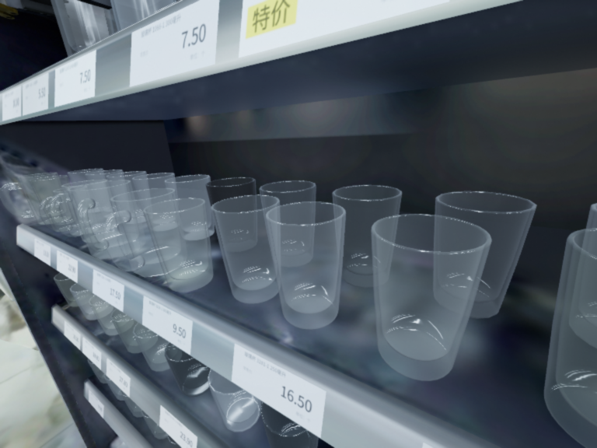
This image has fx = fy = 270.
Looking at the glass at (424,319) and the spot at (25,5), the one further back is the spot at (25,5).
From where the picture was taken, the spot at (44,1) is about 339 mm away.
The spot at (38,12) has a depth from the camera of 338 mm.
